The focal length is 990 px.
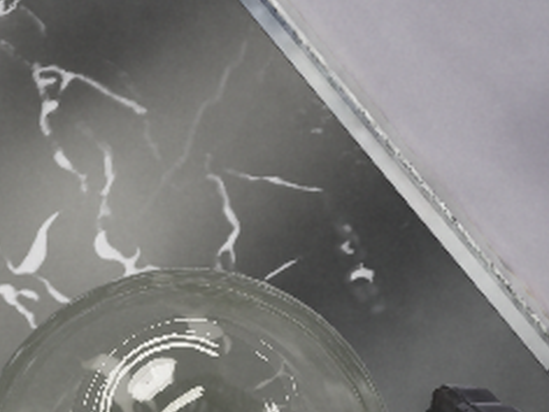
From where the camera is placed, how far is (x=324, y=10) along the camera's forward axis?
0.321 meters

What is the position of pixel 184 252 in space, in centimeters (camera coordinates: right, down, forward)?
(-3.1, 1.6, 33.5)

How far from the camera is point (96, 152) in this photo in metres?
0.337

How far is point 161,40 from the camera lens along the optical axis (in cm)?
34.4

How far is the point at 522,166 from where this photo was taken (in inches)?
10.07

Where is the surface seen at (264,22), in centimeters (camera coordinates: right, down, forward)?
(-0.4, -6.9, 37.6)

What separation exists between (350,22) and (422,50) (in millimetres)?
48

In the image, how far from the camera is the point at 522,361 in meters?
0.339

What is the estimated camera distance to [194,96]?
0.343m

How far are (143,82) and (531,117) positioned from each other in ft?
0.516

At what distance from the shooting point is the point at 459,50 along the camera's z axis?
0.771 feet

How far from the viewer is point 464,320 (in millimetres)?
340

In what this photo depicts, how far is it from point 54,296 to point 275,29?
131mm

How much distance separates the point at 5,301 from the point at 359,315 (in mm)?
120

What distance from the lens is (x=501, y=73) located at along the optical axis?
0.222 metres

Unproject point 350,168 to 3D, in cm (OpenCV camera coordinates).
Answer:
(2.6, -1.3, 34.3)

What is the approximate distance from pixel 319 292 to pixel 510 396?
0.073m
